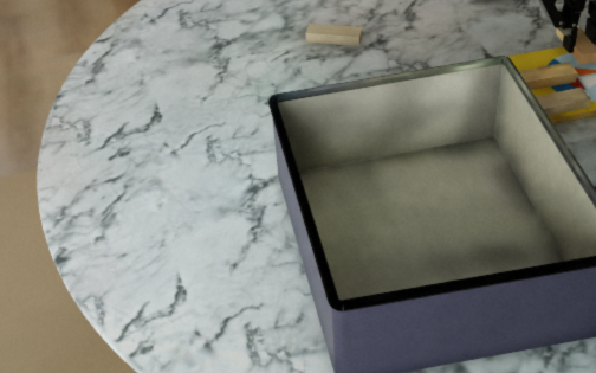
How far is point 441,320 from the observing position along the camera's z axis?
0.77 meters

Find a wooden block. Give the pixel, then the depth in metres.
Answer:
(590, 55), 1.109 metres

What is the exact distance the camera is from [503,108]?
1004 millimetres

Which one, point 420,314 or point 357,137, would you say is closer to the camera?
point 420,314

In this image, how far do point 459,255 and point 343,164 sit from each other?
0.19 metres

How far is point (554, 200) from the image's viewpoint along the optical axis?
0.90 m

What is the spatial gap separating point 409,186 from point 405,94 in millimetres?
104

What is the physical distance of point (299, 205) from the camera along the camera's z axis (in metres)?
0.82

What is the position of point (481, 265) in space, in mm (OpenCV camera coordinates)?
(187, 81, 903)

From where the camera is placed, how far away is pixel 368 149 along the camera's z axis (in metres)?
1.02

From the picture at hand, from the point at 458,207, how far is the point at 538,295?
20.9 centimetres

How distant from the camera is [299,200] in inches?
32.50

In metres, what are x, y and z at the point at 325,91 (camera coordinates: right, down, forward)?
(0.030, -0.102, 0.951)

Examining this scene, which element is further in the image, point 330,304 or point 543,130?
point 543,130

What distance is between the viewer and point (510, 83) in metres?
0.97

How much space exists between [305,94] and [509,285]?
1.039 feet

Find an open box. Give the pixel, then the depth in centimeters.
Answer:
(462, 172), 100.7 centimeters

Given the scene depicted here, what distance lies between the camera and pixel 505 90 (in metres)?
0.99

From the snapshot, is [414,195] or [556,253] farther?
[414,195]
